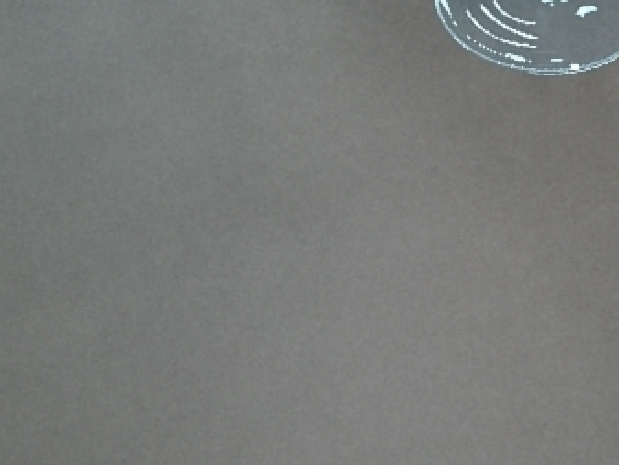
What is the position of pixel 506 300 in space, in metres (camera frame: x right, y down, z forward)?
(0.056, 0.019, 0.507)

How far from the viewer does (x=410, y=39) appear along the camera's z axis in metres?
0.581

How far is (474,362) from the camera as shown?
1.617ft

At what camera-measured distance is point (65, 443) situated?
481 mm

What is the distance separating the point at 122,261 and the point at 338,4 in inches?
5.00

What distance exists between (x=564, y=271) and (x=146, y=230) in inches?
4.84

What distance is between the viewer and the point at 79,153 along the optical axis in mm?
553

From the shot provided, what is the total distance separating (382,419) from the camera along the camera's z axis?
482 millimetres

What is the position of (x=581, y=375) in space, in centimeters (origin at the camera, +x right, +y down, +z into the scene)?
(7.4, 3.9, 48.8)

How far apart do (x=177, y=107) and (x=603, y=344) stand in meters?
0.157

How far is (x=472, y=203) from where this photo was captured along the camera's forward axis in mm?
532

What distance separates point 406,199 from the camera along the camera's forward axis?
53.4 centimetres

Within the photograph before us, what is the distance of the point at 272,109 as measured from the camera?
0.562 meters

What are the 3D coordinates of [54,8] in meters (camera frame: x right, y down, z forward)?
(-0.084, -0.074, 0.598)

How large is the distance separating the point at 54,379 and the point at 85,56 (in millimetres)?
130

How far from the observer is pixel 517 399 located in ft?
1.588

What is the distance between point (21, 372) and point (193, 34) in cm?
14.2

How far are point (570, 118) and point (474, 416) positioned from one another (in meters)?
0.117
